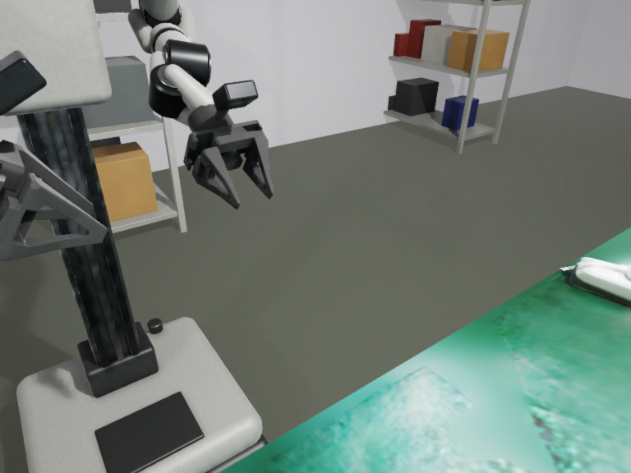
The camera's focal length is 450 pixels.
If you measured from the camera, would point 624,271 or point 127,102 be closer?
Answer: point 624,271
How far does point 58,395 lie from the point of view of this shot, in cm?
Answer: 109.3cm
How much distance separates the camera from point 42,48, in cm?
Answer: 63.3cm
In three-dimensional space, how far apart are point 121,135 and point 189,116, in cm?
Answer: 138.3cm
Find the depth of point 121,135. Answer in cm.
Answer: 182.1cm
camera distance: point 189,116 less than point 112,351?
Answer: yes
